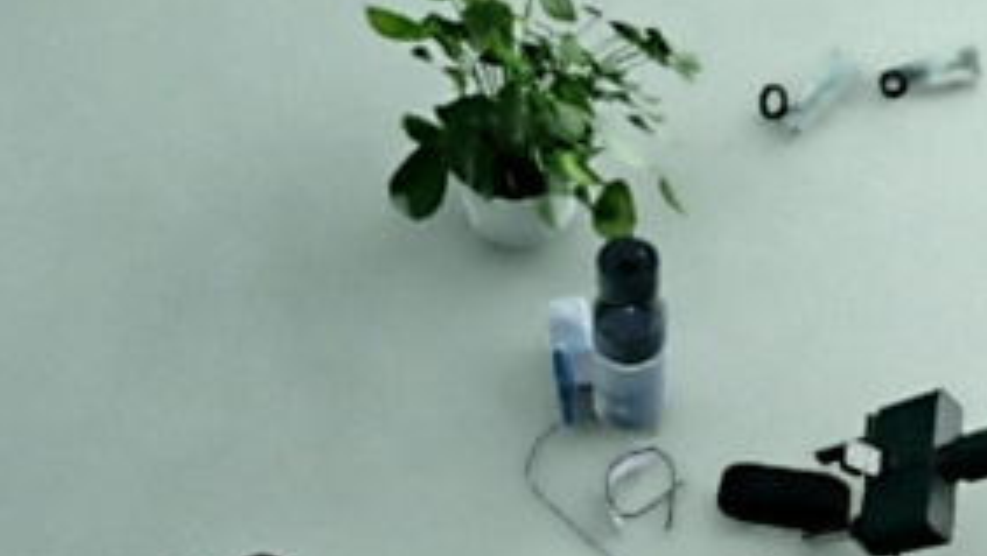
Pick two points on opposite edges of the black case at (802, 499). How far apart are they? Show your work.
Actual size ≈ 13.1 cm
Edge pixels: (717, 487), (850, 506)
Apparent size = √((850 - 717)² + (506 - 487)²) = 134 px
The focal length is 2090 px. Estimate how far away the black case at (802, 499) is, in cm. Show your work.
Depth = focal length · actual size / apparent size = 2090 · 13.1 / 134 = 204.3 cm
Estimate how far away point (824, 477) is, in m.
2.045
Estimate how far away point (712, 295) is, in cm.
223.8
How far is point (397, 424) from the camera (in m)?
2.119
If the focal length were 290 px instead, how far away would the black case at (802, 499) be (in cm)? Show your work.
Depth = focal length · actual size / apparent size = 290 · 13.1 / 134 = 28.4 cm
